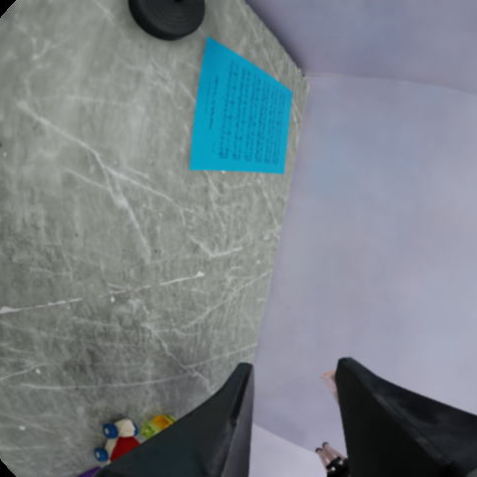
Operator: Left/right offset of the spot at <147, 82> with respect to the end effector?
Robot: left 15.4 centimeters
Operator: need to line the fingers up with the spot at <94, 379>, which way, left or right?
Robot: left
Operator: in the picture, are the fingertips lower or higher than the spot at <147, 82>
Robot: lower
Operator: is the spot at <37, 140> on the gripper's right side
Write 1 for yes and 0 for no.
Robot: 0
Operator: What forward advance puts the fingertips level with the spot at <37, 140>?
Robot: 2.5 centimeters
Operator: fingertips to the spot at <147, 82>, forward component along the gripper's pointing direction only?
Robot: 9.8 centimeters
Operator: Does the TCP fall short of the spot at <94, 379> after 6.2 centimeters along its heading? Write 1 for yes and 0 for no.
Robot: 1
